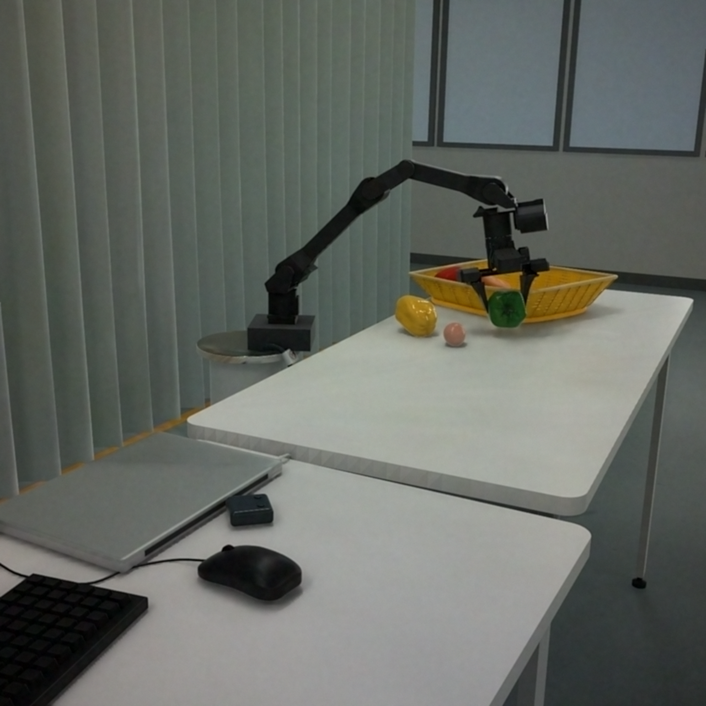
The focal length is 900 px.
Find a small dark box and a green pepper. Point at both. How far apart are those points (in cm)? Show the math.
Small dark box: pixel (250, 503), depth: about 107.2 cm
Green pepper: pixel (509, 310), depth: about 186.5 cm
Offset across the image: about 52.3 cm
Depth offset = 186.5 - 107.2 = 79.3 cm
Straight-line distance = sqrt(offset across the image^2 + depth offset^2) = sqrt(52.3^2 + 79.3^2) = 95.0 cm
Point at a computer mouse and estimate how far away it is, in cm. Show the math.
Pixel: (274, 575)
Opposite edges: (242, 593), (260, 546)
Span in the image = sqrt((260 - 242)^2 + (593 - 546)^2) = 50 px
Physical span: about 5.3 cm
Depth = focal length * physical span / span in the image = 900 * 5.3 / 50 = 95.4 cm
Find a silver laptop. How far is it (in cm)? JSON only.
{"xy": [82, 521], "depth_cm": 102.4}
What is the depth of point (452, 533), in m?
1.054
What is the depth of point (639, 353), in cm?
177.7
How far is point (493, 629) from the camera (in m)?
0.861
